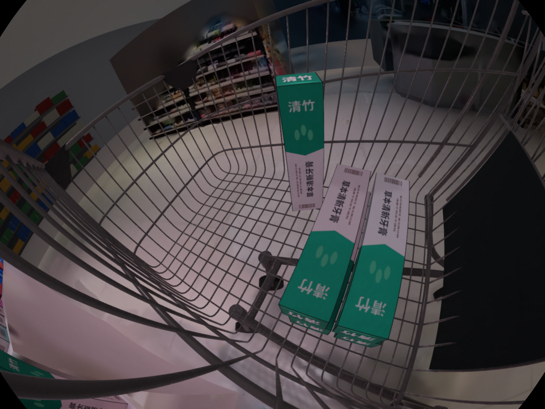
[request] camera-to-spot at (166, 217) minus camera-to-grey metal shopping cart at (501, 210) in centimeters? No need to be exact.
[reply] around 22 cm
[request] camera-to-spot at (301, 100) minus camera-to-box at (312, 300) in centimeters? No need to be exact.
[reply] around 3 cm
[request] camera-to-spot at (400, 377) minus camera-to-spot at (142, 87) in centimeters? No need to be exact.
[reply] around -10 cm
